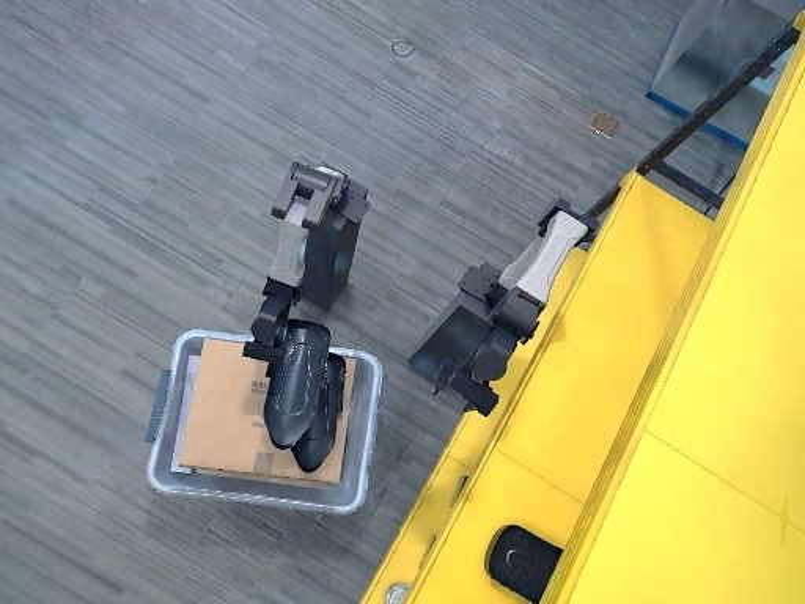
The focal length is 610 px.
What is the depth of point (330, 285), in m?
2.015
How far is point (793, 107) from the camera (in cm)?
104.7
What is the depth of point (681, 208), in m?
1.812
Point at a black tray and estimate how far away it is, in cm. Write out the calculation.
Location: (301, 392)
Endpoints: (284, 449), (304, 319)
Span in pixels = √((304 − 284)² + (449 − 319)²) = 132 px
Actual span ≈ 32.7 cm
Distance = focal length × actual span ÷ span in pixels = 610 × 32.7 ÷ 132 = 151.1 cm
